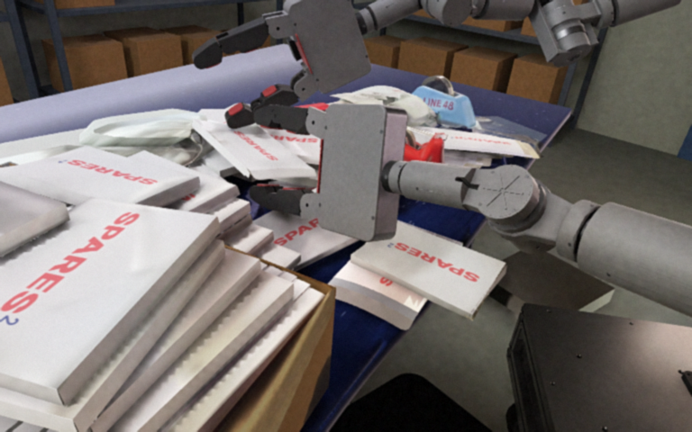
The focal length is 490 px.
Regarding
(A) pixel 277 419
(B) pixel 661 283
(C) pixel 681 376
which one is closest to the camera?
(B) pixel 661 283

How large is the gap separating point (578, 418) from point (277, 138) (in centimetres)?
82.0

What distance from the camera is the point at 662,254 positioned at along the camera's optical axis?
1.317 ft

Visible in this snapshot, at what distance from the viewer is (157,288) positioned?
14.48 inches

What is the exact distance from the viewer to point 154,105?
4.395 feet

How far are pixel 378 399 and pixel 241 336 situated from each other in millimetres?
719

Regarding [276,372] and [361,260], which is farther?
[361,260]

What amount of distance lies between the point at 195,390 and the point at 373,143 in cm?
36.5

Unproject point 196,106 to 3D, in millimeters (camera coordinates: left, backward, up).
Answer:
(416, -1357, 305)

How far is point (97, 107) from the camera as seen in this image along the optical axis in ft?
4.26

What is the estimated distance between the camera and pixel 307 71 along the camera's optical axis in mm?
916

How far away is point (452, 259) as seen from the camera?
0.75 m

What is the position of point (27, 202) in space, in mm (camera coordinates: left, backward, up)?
(271, -415, 12)

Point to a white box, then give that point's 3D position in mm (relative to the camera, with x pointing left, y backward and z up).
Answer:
[258, 157], at (152, -843, 102)

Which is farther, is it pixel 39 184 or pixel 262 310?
pixel 39 184

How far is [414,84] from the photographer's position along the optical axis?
1703mm

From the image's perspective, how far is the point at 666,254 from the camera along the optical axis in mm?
400

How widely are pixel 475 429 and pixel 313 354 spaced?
66.2cm
